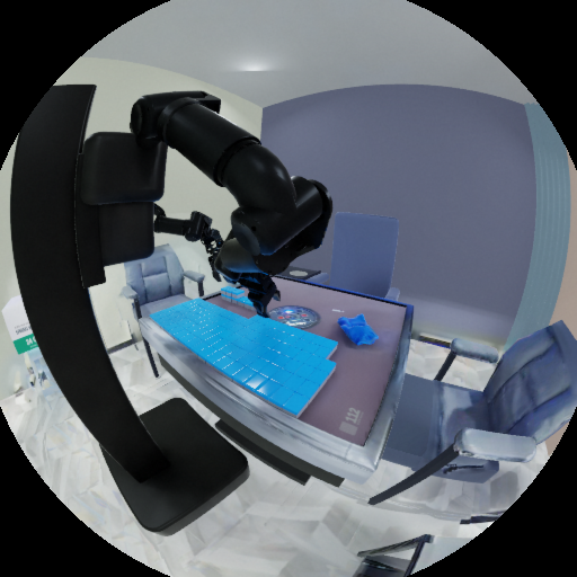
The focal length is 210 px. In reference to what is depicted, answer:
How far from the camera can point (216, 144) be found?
0.208m

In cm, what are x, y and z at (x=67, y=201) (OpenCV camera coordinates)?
(-45.5, -17.9, 24.4)

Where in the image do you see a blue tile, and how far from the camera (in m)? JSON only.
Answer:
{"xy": [282, 393], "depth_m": 0.436}

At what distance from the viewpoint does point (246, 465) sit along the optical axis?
25.68 inches

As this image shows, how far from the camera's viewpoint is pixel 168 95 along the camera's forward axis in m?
0.214

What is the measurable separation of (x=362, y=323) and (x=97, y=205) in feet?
2.778

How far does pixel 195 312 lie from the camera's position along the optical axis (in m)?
0.799

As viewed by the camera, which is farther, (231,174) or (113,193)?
(113,193)

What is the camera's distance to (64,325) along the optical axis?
28.6cm

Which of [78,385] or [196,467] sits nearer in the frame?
[78,385]

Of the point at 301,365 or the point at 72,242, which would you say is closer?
the point at 72,242

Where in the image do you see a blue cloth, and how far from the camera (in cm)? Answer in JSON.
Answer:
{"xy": [355, 328], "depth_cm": 66.6}

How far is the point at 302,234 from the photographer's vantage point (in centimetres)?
37.4

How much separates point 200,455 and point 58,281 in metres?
0.827

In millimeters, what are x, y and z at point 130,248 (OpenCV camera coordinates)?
(-359, -91, 389)

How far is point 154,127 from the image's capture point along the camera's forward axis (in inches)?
9.21

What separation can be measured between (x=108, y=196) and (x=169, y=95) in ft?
0.762

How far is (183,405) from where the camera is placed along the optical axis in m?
0.913

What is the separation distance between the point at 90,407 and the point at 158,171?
2.068ft
